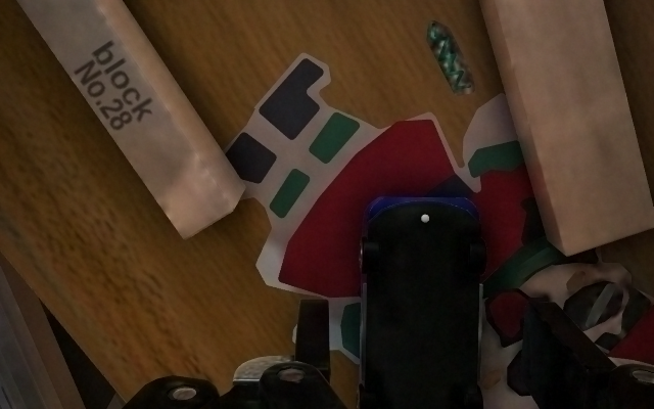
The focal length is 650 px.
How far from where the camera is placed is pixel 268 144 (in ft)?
0.571

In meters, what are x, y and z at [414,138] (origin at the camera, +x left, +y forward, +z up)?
(-0.024, 0.174, 0.018)

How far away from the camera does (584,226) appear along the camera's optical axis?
166 millimetres

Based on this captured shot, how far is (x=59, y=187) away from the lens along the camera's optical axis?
0.176 metres

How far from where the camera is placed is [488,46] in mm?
169

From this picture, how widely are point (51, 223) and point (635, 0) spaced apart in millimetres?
166

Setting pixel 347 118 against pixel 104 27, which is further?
pixel 347 118

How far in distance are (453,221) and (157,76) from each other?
0.271 feet

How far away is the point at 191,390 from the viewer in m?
0.111

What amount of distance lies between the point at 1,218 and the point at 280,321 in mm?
82

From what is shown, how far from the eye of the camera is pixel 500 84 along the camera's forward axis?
17.1cm

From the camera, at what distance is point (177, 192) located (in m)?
0.151

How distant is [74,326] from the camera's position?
0.186 meters

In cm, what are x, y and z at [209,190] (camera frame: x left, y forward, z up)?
(2.7, 15.1, 0.3)

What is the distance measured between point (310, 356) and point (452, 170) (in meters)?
0.072

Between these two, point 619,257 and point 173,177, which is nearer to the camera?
point 173,177

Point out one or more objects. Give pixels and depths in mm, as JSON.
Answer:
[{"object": "wooden block", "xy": [93, 35], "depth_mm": 142}, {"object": "toy car", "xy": [434, 241], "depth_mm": 169}]

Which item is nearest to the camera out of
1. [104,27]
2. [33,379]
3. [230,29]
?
[104,27]
